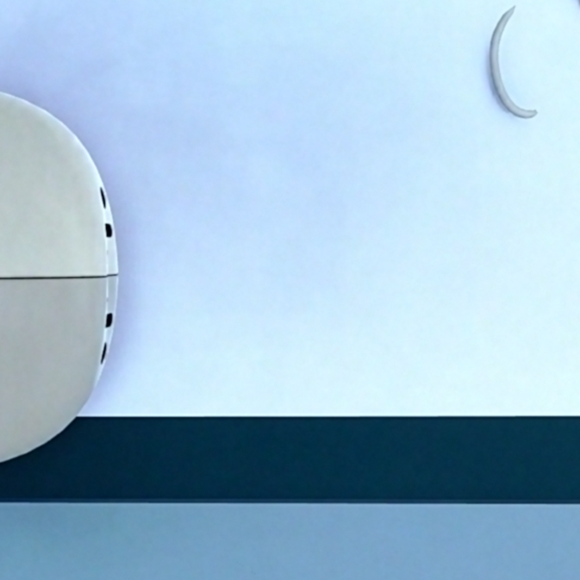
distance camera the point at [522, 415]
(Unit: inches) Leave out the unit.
8.6
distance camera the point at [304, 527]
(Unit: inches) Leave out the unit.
8.4
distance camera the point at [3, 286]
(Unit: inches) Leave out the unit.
6.3
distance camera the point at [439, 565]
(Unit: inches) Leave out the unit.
8.5
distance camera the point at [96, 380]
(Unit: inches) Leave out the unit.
6.9
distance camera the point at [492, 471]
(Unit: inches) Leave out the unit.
8.6
